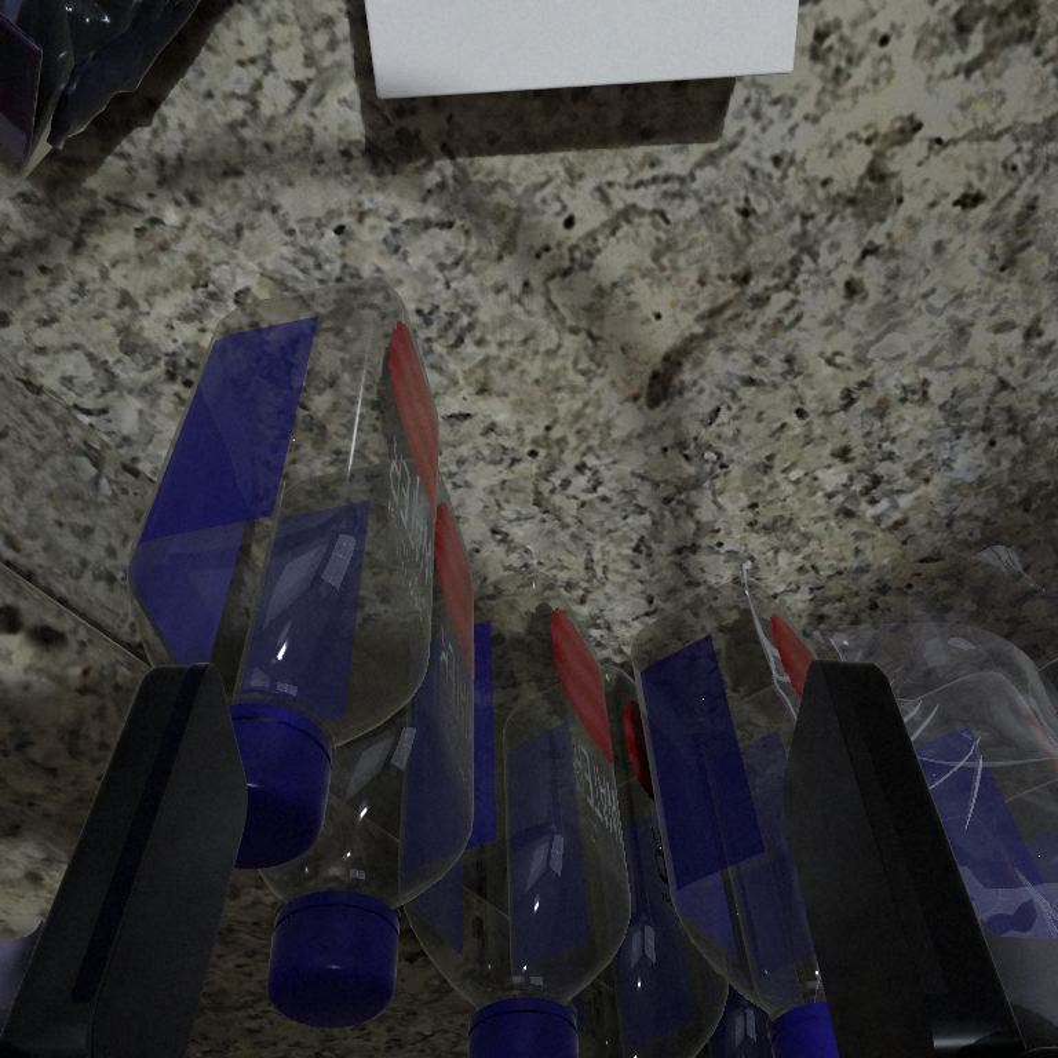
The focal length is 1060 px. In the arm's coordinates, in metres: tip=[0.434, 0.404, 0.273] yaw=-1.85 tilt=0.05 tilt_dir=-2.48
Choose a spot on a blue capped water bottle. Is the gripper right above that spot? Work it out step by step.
Blue capped water bottle: pixel (281, 451)
Spot straight below the gripper: (485, 53)
Error right in the image ~ -0.051 m
Error up in the image ~ -0.064 m
Image right, in the arm's axes = (cos(yaw), sin(yaw)) = (cos(-1.85), sin(-1.85)) = (-0.276, -0.961)
Image up, in the arm's axes = (-sin(yaw), cos(yaw)) = (0.961, -0.276)
Move = error right * image right + error up * image up = -0.051 * (-0.276, -0.961) + (-0.064) * (0.961, -0.276) = (-0.047, 0.067) m
New position = tip + move = (0.434, 0.404) + (-0.047, 0.067) = (0.387, 0.471) m
Length of the move = sqrt((-0.047)**2 + 0.067**2) = 0.082 m
Lined up (within 0.02 m)? 0.082 >= 0.02, so no
